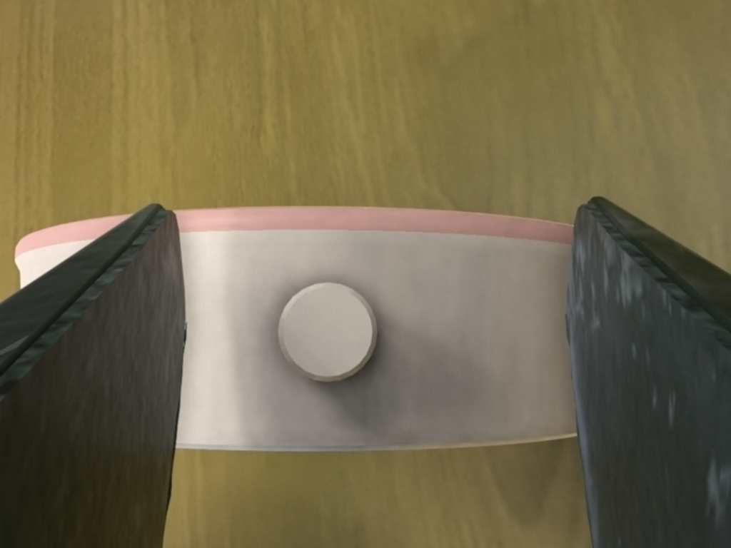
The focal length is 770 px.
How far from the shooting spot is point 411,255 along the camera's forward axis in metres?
0.09

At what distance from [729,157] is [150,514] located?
137 mm

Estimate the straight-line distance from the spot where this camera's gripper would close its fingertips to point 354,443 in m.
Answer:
0.01

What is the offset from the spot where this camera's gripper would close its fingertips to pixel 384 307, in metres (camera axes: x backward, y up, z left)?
(-0.006, 0.002, 0.000)

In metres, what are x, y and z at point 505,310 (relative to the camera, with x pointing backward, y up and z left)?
(-0.095, -0.004, -0.017)

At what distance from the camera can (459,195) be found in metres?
0.19

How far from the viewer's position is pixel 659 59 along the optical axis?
16.9cm

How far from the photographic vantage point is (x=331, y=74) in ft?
0.71

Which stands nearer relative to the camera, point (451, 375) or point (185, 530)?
point (451, 375)

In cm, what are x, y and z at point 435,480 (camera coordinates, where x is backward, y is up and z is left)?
(-17.8, -4.8, -1.6)

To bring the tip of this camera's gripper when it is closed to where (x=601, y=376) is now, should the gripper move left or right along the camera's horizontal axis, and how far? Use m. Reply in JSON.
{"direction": "right", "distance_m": 0.020}

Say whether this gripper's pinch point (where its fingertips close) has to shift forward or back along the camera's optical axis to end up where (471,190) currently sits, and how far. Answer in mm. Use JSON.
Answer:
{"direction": "forward", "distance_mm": 103}

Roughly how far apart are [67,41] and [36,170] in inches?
1.93

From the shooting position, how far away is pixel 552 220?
0.574 ft

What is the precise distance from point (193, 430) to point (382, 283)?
0.03 meters

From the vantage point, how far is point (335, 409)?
0.291 ft

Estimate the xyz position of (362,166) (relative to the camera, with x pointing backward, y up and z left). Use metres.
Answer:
(-0.205, 0.028, 0.001)

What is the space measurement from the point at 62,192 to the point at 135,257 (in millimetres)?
225

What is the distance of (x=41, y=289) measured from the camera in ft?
0.18

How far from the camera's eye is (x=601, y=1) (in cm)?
17.9

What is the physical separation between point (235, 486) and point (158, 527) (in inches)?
5.57

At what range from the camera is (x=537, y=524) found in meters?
0.16

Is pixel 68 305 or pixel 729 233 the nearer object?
pixel 68 305

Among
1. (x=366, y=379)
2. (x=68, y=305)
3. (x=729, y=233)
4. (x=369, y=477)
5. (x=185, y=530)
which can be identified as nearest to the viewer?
(x=68, y=305)

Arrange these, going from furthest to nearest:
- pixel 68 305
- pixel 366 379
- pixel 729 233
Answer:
pixel 729 233 > pixel 366 379 > pixel 68 305

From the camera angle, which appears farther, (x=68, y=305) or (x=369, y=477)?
(x=369, y=477)

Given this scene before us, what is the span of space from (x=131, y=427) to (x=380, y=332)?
0.03 metres
